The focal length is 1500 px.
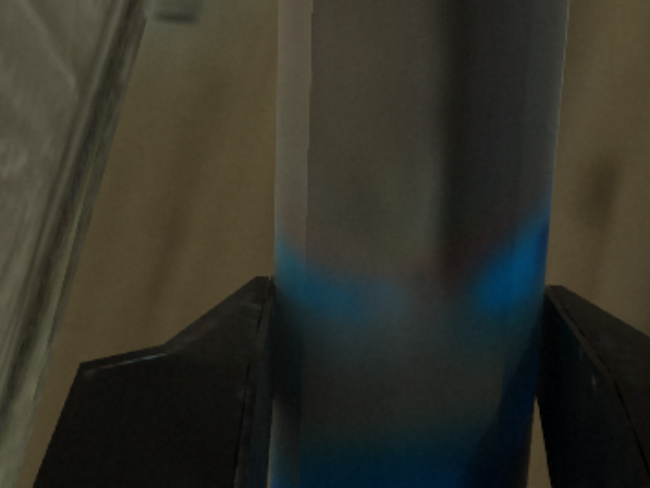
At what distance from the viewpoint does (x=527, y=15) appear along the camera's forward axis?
0.11 m

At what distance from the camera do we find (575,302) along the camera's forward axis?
124 millimetres

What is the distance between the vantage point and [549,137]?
0.12 metres

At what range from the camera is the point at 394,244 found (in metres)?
0.12

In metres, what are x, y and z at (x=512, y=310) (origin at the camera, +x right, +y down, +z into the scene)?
(0.015, 0.005, 0.121)

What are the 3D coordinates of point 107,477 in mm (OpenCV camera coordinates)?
(-12, 13, 86)

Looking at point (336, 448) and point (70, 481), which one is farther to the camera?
point (336, 448)

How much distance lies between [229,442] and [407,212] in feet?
0.10

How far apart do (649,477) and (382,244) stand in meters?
0.04

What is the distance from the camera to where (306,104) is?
0.12m

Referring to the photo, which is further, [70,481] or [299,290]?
[299,290]

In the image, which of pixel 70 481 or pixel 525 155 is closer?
pixel 70 481

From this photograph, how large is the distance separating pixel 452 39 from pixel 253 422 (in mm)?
34

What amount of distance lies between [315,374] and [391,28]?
0.03m

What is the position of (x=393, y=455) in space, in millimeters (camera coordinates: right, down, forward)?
(6, 17, 122)

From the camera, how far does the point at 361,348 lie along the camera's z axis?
120 millimetres

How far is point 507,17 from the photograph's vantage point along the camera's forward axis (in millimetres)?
111

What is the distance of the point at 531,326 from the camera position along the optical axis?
12.4 centimetres

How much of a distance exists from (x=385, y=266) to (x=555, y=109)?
0.061 feet

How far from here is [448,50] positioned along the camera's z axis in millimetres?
111
